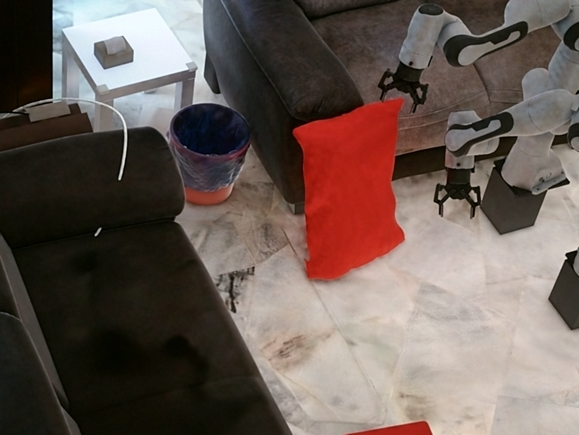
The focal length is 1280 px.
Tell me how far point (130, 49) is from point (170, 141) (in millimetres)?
337

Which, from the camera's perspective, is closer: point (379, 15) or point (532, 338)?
point (532, 338)

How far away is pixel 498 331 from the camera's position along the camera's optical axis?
409.1cm

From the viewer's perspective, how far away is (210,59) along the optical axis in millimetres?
4545

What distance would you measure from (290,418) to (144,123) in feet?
4.319

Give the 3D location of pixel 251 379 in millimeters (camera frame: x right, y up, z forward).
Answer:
(-98, -419, 3311)

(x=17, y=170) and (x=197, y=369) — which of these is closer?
(x=197, y=369)

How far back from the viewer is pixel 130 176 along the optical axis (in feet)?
11.723

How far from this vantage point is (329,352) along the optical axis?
3942mm

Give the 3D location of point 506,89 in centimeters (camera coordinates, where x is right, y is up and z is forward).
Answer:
(72.8, 42.8, 429.0)

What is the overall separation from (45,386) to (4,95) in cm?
200.7

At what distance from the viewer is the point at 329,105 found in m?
3.916

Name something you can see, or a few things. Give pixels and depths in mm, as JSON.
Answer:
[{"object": "red pillow", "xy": [366, 204], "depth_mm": 4029}, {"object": "tissue box", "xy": [121, 51], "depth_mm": 4183}, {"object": "white side table", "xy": [159, 66], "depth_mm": 4239}, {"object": "trash bin", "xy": [193, 132], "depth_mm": 4310}]

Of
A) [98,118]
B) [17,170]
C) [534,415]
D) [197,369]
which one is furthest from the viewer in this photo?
[98,118]

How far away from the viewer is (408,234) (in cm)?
433.6

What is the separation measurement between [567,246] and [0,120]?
6.415 feet

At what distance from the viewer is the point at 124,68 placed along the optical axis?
420.9 cm

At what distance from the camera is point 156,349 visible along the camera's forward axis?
3305 mm
